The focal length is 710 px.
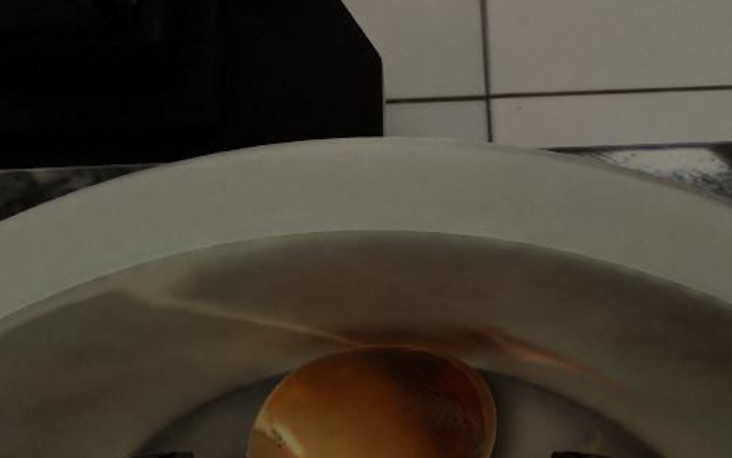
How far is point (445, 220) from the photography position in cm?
9.6

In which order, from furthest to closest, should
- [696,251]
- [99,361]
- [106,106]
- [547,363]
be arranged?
[106,106]
[547,363]
[99,361]
[696,251]

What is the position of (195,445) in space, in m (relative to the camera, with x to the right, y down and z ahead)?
(-0.043, 0.054, 0.179)

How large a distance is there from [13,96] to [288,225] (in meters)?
0.716

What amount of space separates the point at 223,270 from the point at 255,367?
0.220 ft

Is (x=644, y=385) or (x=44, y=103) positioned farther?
(x=44, y=103)

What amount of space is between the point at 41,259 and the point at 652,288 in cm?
8.3

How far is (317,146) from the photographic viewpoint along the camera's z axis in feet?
0.330

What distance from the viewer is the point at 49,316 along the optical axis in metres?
0.102

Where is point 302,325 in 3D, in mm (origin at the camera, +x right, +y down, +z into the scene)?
(-13, 19, 143)

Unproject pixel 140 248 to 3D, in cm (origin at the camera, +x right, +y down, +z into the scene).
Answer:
(-3.1, 0.3, 9.8)

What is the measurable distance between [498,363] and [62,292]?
0.334 ft

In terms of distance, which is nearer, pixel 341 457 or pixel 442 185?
pixel 442 185

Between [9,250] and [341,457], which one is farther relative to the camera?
[341,457]

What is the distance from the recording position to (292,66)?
0.729 meters

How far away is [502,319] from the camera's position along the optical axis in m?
0.131

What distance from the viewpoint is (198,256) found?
0.100 metres

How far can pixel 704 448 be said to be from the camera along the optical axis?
14.7cm

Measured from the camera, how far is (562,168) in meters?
0.097

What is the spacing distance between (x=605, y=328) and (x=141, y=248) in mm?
74

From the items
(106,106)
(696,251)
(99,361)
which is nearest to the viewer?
(696,251)

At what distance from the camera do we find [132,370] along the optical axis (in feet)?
0.450

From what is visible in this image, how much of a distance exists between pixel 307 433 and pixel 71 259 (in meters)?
0.061
